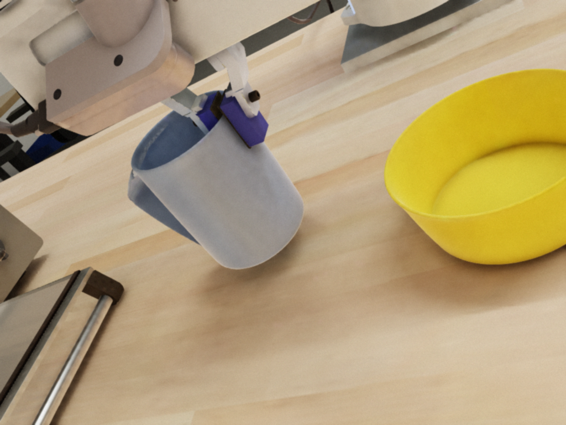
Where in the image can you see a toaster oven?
(43, 317)

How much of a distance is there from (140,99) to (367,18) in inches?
13.22

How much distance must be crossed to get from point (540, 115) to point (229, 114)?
0.615ft

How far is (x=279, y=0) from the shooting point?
265 mm

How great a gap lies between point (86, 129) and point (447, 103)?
21.9cm

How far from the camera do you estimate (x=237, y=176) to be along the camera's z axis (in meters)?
0.339

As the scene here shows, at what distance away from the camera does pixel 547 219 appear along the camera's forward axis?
261 millimetres

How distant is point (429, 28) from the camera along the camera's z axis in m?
0.524

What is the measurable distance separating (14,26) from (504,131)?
292mm

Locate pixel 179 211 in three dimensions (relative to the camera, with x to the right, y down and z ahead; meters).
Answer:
(-0.067, -0.001, 0.352)

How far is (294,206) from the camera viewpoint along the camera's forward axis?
1.237 ft

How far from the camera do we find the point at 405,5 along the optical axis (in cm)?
50.6

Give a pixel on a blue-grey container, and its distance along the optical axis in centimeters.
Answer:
(184, 161), 32.2 centimeters

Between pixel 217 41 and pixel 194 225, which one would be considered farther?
pixel 194 225

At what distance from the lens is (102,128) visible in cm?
31.0

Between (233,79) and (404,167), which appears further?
(404,167)

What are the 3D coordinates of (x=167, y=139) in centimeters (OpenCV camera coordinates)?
(-8.2, -5.2, 38.9)

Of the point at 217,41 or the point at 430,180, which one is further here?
the point at 430,180

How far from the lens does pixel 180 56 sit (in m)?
0.275
